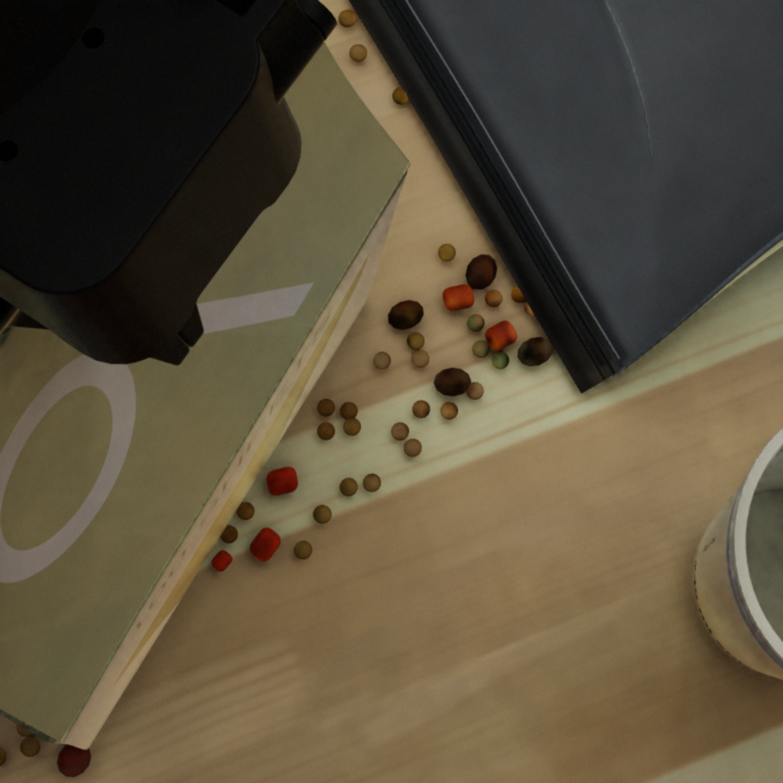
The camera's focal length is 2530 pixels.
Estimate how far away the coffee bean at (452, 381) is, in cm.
77.3
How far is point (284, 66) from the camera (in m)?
0.355
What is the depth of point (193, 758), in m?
0.720
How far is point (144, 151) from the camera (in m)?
0.345
